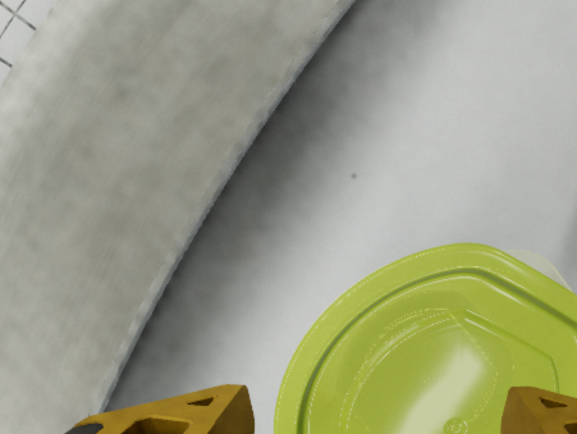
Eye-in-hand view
Give the depth of the spot at pixel 42,352 relative to the camera. Give it in inches. Round it. Number only. 7
Does the white wire rack near 28,314 sit beyond the 3in mark from the camera? Yes
Quick one: depth of the spot at pixel 177,159 (inches)? Round it. Number only. 7
If I'm looking through this camera, how far away is the spot at pixel 264,109 (inches)? Round it. Number only. 7
What distance is the spot at pixel 63,288 from the camera at (inches)? Round it. Number only. 8
Depth to the spot at pixel 17,289, please. Give it in inches. Round it. Number only. 8
Give the depth of the spot at pixel 151,293 relative to the camera. Give it in inches. Round it. Number only. 7
Checking: how far is the spot at pixel 175,154 from my camera right now (inches)? Round it. Number only. 7
